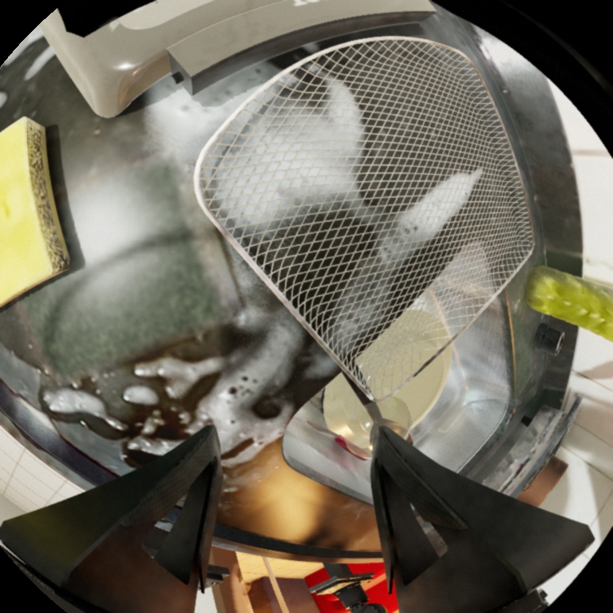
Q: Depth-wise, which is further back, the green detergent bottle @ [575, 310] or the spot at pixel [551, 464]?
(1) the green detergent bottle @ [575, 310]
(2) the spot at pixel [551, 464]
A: 2
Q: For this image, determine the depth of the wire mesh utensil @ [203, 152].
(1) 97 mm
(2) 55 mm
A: 1
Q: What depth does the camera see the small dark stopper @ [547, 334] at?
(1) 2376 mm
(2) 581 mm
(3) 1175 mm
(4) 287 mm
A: 4
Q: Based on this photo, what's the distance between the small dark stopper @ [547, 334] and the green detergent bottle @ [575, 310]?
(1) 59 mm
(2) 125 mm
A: 2
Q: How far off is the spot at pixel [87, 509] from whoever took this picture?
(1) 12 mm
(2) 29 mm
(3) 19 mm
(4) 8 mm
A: 2
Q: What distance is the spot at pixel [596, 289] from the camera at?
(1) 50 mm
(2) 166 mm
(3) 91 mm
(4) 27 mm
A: 2
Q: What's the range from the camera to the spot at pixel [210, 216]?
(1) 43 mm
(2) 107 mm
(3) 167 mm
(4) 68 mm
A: 2
